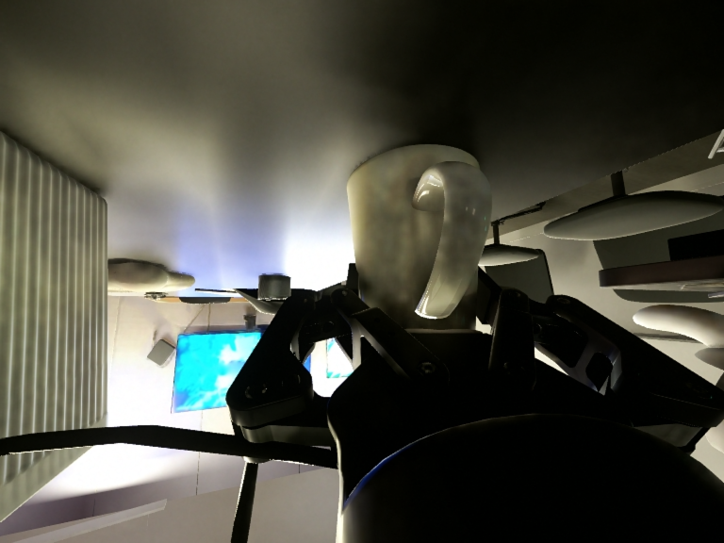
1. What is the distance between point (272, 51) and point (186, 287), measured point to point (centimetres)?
65.7 cm.
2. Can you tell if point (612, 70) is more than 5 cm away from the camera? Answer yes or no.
Yes.
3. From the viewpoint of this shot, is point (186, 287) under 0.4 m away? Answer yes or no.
No.
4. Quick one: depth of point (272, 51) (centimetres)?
7.8 cm.
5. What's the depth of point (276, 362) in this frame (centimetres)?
8.0 cm.
